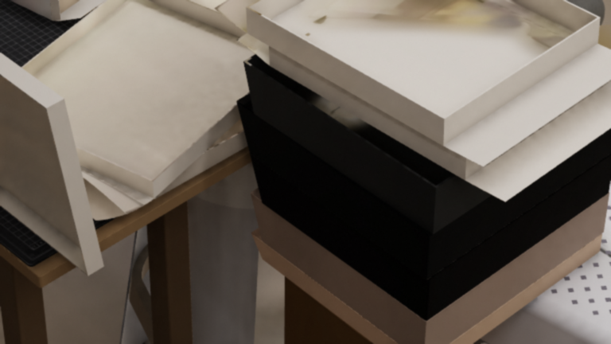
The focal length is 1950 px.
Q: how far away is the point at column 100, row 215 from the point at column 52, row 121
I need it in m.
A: 0.25
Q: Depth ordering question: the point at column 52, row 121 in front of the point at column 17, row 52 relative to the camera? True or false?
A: True.
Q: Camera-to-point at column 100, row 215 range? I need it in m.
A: 2.27
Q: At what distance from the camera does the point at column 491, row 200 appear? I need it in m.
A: 2.20
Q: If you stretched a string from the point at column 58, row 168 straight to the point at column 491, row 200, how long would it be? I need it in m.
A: 0.49
